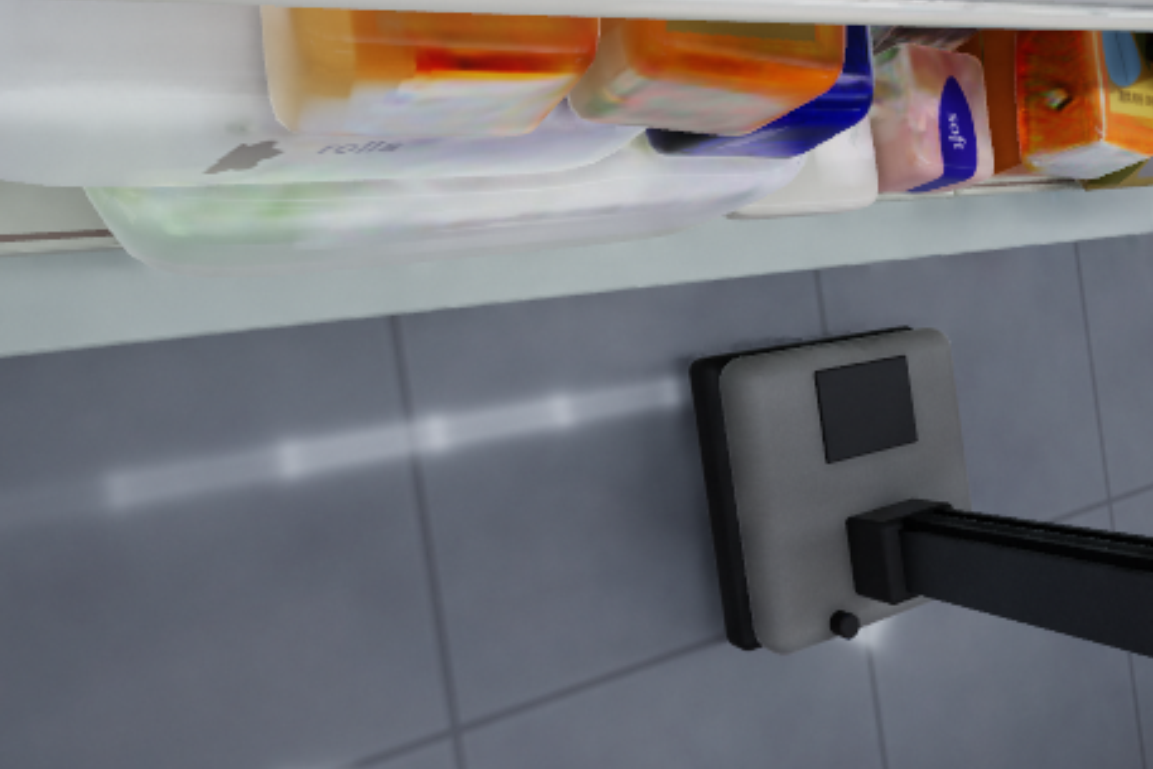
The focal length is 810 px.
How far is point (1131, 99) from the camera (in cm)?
85.7
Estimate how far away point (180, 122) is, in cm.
35.3
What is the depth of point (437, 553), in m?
1.198
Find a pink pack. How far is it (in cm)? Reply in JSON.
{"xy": [949, 139], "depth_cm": 86.5}
